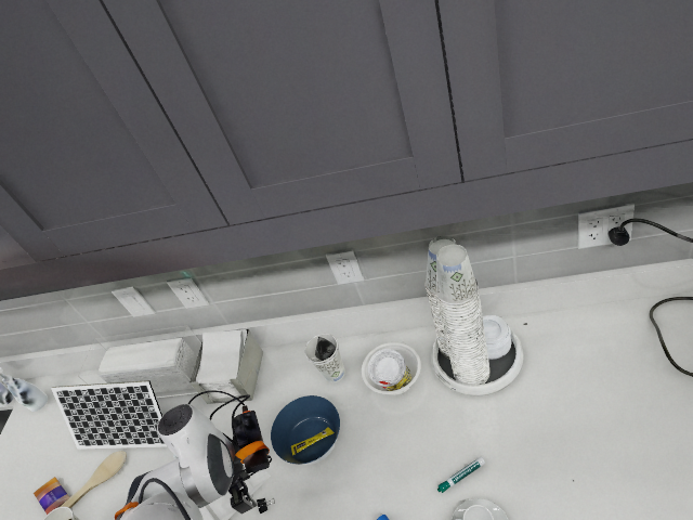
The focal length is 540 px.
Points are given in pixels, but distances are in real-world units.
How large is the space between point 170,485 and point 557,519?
2.484 feet

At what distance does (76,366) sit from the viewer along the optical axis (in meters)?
1.718

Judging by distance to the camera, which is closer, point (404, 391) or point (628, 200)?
point (628, 200)

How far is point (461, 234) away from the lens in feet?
4.168

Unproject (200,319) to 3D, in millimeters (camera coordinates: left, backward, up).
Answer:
(419, -1546, -170)

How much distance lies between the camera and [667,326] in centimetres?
130.6

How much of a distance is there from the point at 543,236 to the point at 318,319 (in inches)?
24.57

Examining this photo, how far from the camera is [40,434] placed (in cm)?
160.0

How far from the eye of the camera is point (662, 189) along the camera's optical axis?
1.153 m

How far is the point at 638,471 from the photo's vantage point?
3.624 ft

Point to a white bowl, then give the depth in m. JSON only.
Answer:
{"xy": [397, 347], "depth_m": 1.420}

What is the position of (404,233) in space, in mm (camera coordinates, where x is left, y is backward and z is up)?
(-137, -1275, 63)

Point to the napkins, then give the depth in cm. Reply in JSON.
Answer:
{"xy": [217, 364], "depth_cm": 147.8}

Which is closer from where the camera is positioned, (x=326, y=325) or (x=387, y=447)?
(x=387, y=447)

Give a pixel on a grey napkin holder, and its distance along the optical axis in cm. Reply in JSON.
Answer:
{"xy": [249, 353], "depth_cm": 150.0}

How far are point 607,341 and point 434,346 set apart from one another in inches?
16.57

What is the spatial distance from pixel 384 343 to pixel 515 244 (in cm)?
42.3

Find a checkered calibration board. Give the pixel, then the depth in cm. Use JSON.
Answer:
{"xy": [82, 410], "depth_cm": 146.3}

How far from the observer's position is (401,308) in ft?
4.736

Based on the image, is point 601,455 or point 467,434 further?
point 467,434

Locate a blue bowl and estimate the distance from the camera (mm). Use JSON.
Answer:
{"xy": [303, 427], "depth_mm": 1375}

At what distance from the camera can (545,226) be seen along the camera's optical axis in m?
1.243
